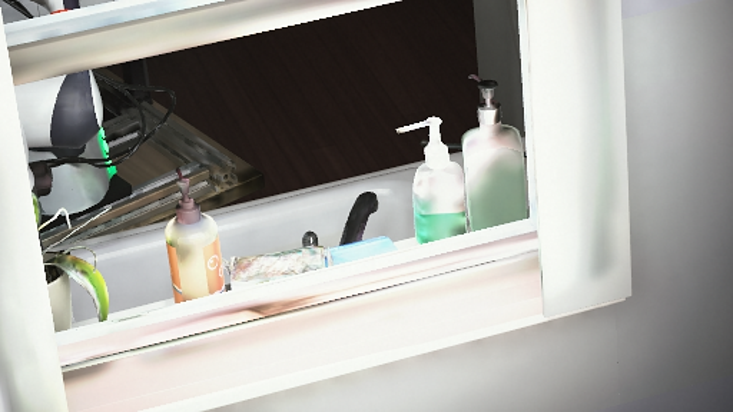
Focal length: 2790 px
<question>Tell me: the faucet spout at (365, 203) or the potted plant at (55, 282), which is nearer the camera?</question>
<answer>The potted plant</answer>
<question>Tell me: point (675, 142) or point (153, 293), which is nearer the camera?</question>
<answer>Point (675, 142)</answer>
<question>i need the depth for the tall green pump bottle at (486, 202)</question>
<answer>3.41 m</answer>
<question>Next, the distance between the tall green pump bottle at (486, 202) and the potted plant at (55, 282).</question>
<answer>0.54 m</answer>
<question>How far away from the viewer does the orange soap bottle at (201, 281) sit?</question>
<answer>3.30 m</answer>
